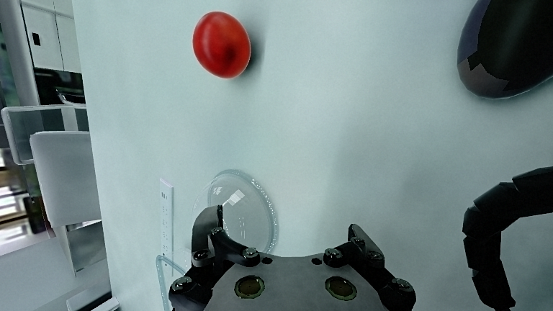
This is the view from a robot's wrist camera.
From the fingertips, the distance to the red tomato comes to 22 centimetres.
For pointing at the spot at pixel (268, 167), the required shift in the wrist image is up.
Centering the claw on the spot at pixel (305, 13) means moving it 3 centimetres to the right and 23 centimetres up.
